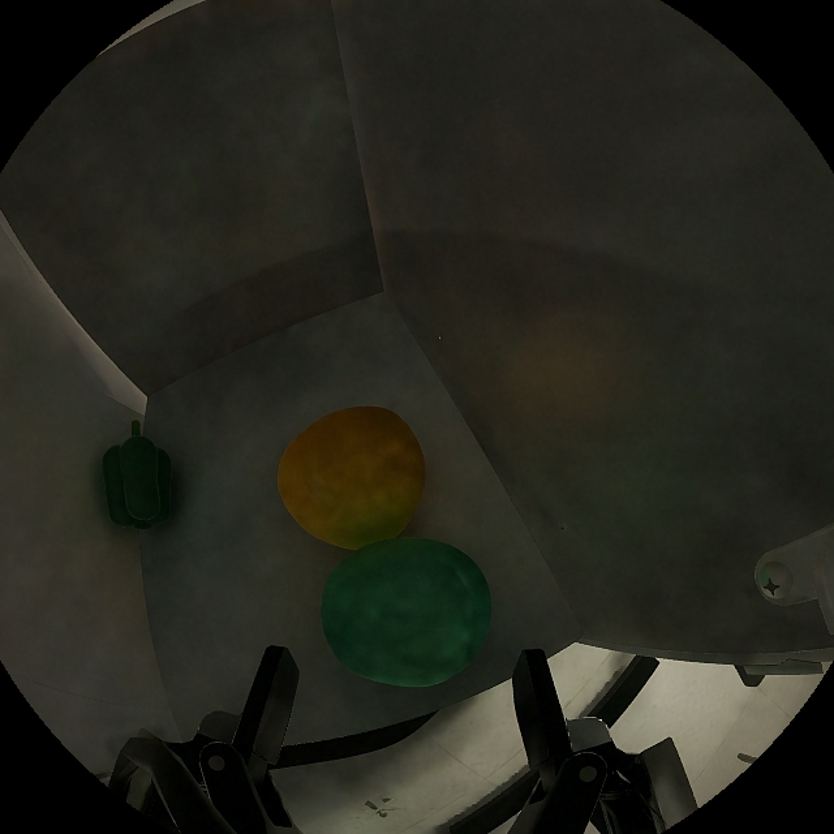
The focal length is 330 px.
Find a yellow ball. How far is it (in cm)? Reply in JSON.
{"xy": [340, 465], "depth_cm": 11.7}
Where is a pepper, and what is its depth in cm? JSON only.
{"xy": [141, 488], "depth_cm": 14.5}
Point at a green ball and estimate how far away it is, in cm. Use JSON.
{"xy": [368, 611], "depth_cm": 8.7}
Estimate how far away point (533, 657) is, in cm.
7.7
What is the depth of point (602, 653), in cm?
55.1
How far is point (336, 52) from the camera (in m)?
0.102
